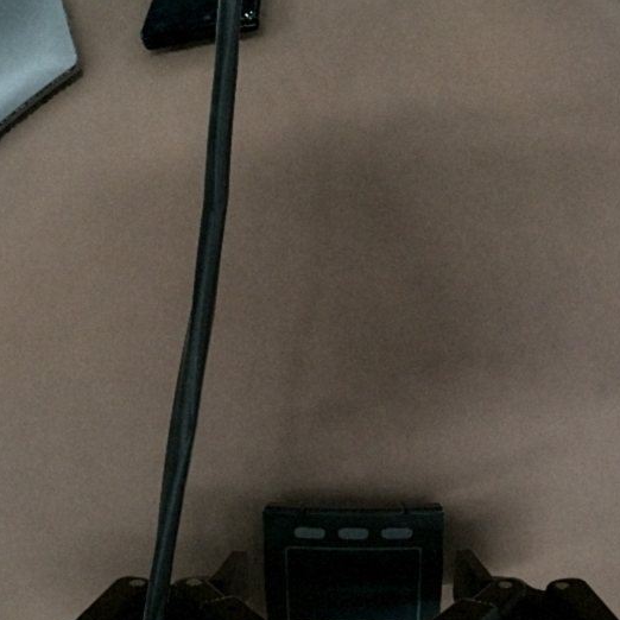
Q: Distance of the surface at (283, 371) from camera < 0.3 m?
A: yep
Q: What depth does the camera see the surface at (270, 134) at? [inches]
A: 8.4
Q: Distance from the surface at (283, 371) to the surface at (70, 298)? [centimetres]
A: 11.8
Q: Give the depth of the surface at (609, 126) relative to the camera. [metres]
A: 0.196
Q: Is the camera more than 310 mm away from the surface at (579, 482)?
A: nope
